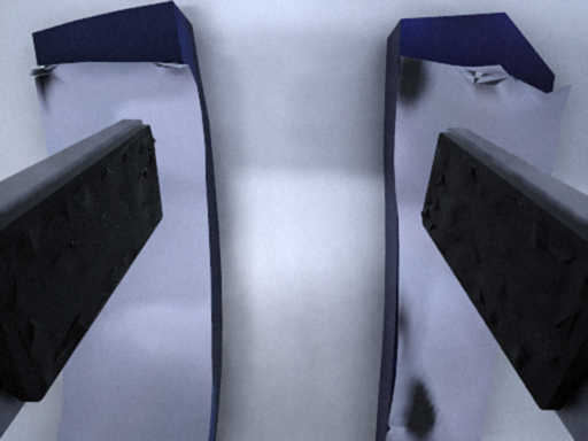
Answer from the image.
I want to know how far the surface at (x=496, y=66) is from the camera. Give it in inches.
4.8 inches
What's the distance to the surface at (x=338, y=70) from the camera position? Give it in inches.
5.8 inches
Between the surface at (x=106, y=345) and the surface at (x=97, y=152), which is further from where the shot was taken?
The surface at (x=106, y=345)
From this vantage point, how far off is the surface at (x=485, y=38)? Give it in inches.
4.9 inches
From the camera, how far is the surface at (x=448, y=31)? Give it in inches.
4.9 inches
